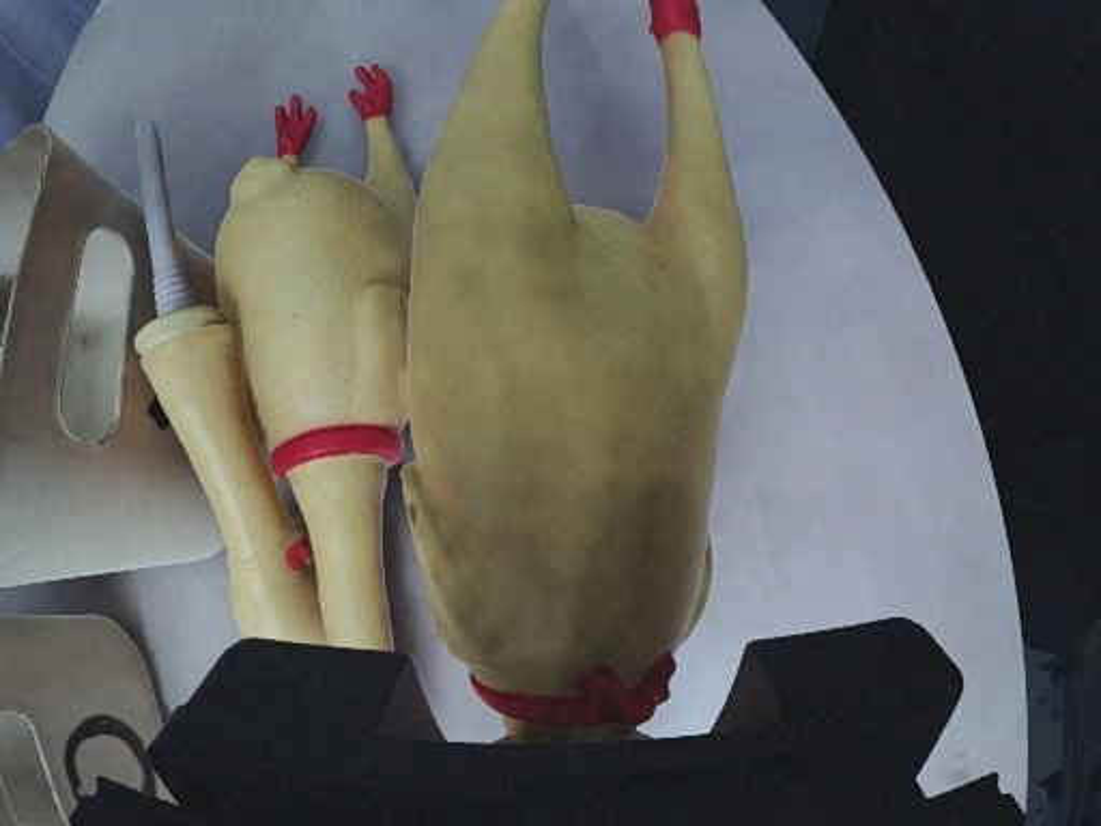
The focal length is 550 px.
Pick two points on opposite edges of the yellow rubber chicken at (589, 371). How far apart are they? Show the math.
True size ≈ 7.3 cm
Edge pixels: (406, 362), (730, 378)
Size in pixels = √((730 − 406)² + (378 − 362)²) = 324 px
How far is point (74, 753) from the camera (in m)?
0.15
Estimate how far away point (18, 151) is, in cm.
13.3
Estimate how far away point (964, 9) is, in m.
0.23
